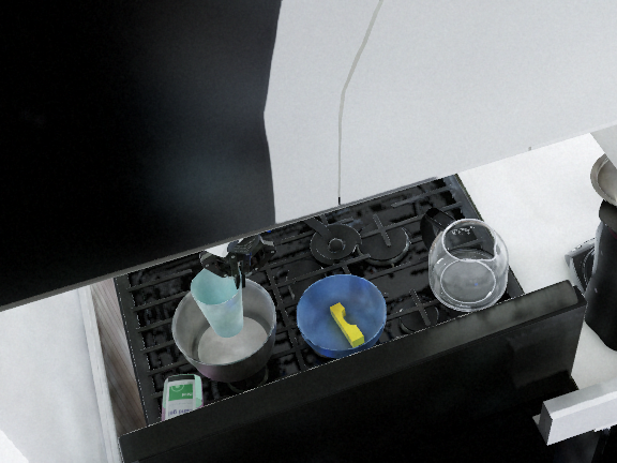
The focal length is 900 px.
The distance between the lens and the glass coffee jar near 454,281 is 1.64 metres.
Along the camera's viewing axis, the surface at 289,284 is 1.80 metres out.
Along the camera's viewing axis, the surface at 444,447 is 1.65 metres out.
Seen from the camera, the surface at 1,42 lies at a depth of 0.67 metres.
